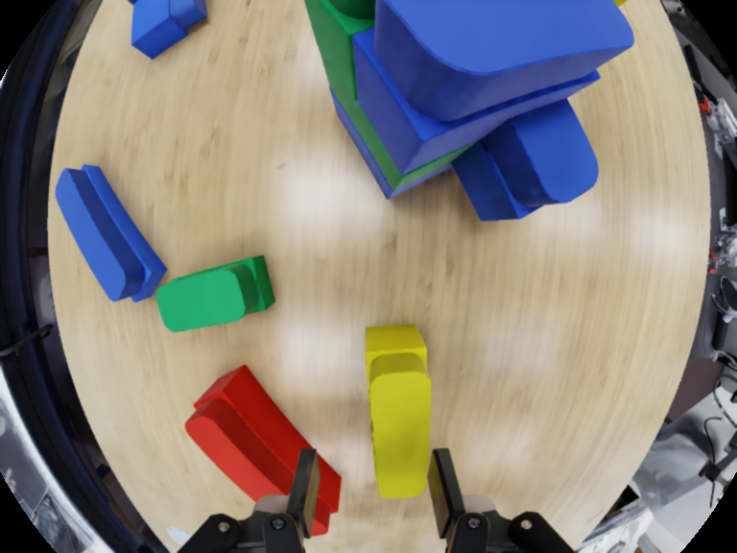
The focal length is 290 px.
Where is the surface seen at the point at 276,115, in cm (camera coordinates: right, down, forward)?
(-5.8, -10.2, 15.6)

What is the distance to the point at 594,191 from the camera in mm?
162

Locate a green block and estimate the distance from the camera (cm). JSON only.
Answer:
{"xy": [212, 290], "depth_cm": 13.4}

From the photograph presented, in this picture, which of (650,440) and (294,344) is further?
(650,440)

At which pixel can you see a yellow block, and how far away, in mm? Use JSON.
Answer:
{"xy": [407, 393], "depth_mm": 122}

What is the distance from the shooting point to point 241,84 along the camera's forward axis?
151 millimetres

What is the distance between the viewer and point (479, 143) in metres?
0.089

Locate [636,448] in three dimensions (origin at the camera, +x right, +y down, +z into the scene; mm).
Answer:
(355, 228, 210)

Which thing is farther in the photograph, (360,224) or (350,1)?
(360,224)

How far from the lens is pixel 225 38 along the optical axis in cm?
14.3

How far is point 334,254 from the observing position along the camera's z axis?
0.170 metres

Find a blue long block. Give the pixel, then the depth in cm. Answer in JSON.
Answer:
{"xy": [102, 217], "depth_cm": 13.6}

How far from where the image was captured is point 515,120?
0.220 ft

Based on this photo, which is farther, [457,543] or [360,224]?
[360,224]

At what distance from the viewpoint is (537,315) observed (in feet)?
0.580

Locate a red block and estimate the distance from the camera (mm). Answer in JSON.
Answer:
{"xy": [227, 433], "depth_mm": 130}

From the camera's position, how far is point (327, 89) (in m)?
0.153

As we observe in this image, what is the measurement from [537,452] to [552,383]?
0.262 ft

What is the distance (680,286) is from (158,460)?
0.588m

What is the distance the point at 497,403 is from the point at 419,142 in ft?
0.664

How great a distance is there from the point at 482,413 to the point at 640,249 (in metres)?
0.197
